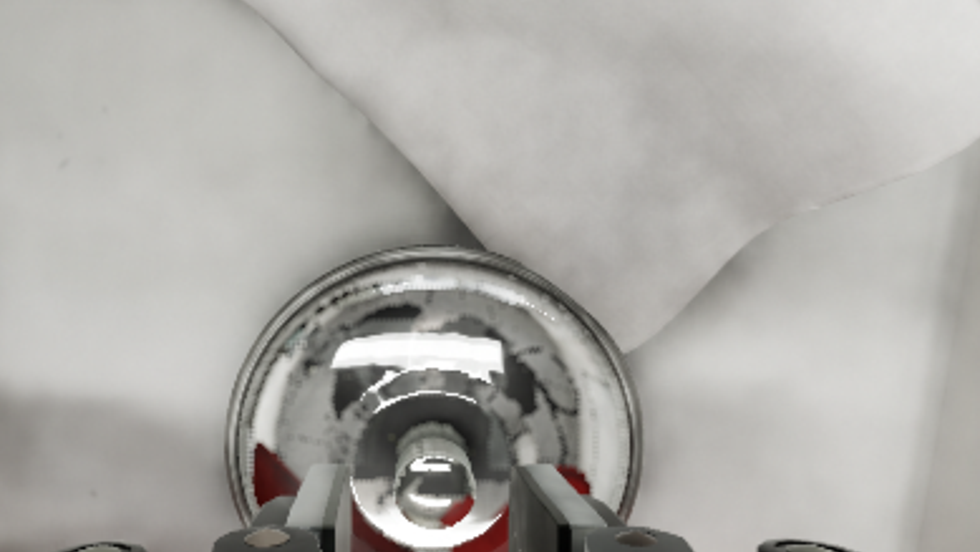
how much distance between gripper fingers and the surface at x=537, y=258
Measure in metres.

around 0.059 metres

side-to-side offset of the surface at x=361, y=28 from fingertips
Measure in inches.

left: 0.5 inches

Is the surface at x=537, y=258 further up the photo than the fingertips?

yes

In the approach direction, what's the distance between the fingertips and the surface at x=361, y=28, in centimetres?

around 2.8 centimetres

